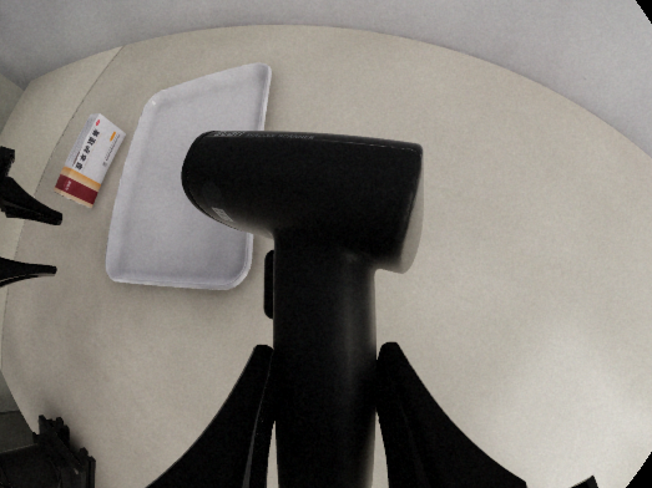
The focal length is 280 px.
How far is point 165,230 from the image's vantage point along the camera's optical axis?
0.25 meters

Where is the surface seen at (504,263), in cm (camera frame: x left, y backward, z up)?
(-15.4, -20.4, -1.7)

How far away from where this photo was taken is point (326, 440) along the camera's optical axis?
0.07m

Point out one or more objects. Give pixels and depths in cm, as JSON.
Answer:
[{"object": "black barcode scanner", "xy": [287, 191], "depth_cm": 8.0}]

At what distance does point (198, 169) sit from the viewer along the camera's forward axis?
0.09 m

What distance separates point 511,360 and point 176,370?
0.31 meters

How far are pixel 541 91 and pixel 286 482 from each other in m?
0.42

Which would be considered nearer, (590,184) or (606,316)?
(606,316)

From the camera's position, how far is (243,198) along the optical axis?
90 millimetres

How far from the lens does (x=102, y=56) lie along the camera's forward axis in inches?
16.51

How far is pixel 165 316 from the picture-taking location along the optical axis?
9.33 inches

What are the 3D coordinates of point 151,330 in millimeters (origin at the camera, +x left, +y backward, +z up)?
(179, -236, -91)

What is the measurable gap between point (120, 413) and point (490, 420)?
0.39 m

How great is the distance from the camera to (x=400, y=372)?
7.9 centimetres

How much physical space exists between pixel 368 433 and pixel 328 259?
0.207 feet

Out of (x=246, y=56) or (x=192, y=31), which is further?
(x=192, y=31)

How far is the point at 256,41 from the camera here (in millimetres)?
308

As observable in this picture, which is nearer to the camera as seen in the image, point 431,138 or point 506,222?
point 506,222
